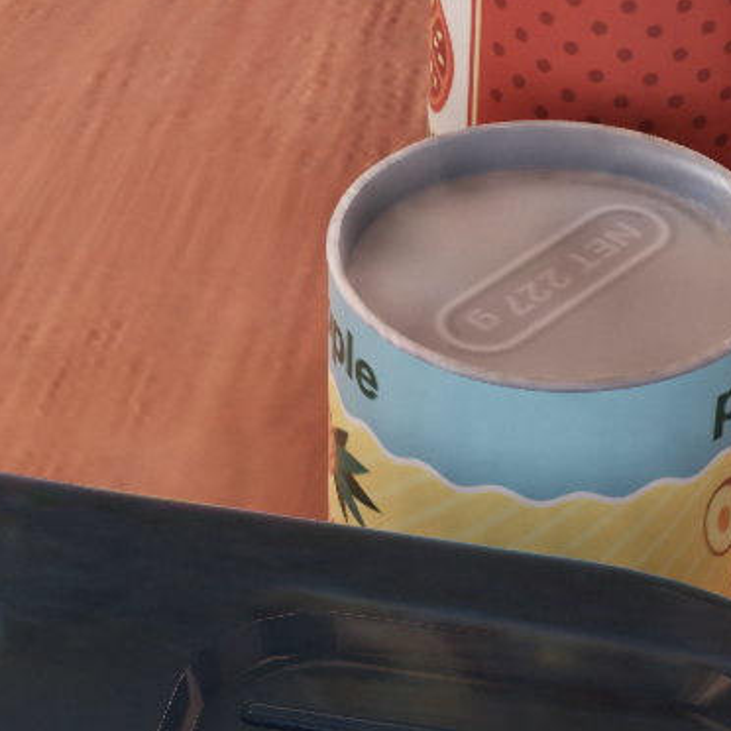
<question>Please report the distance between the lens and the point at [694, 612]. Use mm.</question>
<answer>333 millimeters</answer>
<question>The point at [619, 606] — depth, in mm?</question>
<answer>333 millimeters</answer>
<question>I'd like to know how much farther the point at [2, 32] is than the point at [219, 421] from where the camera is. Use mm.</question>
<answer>99 millimeters</answer>
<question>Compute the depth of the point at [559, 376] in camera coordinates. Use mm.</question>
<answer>365 millimeters</answer>
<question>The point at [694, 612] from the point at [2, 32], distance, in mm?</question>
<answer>251 millimeters</answer>
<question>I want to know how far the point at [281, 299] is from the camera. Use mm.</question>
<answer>461 millimeters</answer>
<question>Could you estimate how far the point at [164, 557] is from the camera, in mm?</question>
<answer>340 millimeters</answer>
